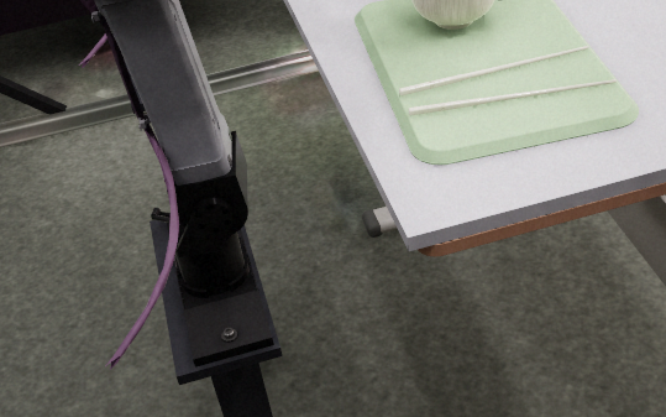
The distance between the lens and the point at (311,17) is 1.298 m.
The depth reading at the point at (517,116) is 1.044 m.
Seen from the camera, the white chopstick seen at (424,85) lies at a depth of 1.101 m.
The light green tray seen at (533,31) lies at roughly 1.180 m from the camera.
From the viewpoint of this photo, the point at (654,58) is 1.125 m away.
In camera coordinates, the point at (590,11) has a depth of 1.225 m.
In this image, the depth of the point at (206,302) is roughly 0.877 m.
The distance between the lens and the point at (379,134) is 1.073 m.
